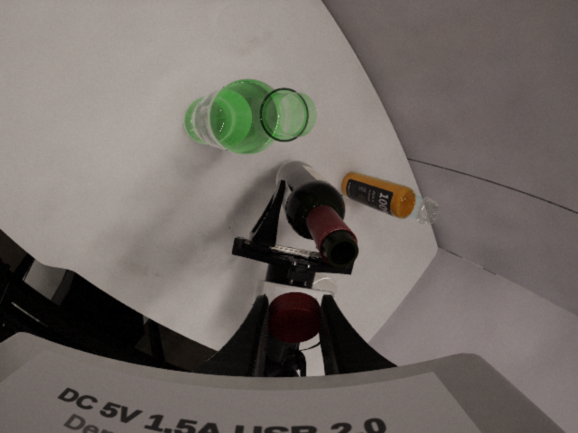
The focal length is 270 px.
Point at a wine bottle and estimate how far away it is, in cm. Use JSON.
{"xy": [324, 212], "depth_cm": 22.7}
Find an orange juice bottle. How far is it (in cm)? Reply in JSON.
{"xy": [377, 198], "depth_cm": 41.4}
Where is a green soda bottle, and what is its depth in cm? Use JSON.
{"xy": [237, 119], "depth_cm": 16.9}
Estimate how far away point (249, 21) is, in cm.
31.6
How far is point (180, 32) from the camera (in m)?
0.279
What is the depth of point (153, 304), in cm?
37.7
